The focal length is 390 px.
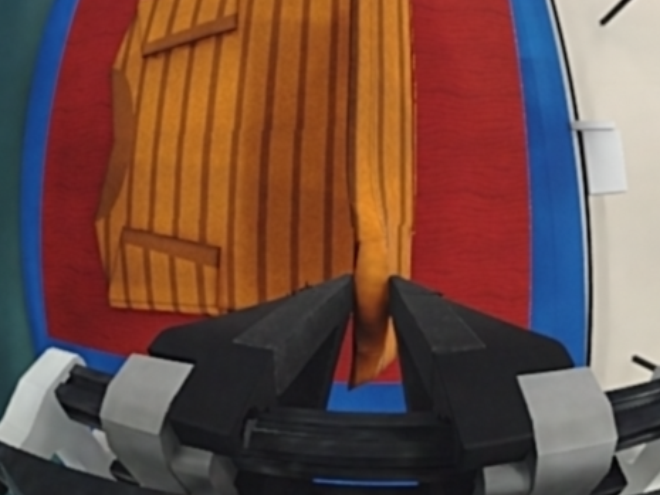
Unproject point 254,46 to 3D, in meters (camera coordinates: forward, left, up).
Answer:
(0.288, 0.068, 0.165)

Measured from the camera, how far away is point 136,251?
0.307 m

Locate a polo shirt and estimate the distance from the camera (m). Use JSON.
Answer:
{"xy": [291, 182], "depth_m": 0.289}

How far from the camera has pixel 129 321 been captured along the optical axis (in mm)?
322

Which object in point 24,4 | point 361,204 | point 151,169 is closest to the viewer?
point 361,204

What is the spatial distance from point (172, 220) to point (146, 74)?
5.44 inches

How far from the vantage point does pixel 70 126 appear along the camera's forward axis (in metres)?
0.325

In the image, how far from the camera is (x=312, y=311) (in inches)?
3.71

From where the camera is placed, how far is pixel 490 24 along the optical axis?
0.264m

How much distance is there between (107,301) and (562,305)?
0.438 m

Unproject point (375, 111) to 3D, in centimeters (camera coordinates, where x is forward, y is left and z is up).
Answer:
(17.0, -2.0, 6.3)

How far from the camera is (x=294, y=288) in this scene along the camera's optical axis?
293 mm

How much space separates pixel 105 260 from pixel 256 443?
1.056 ft

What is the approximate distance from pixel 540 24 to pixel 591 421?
1.404ft

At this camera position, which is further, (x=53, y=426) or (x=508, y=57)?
(x=508, y=57)

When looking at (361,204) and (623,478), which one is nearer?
(623,478)

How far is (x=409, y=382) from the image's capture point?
0.102 meters

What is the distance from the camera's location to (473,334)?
71 mm
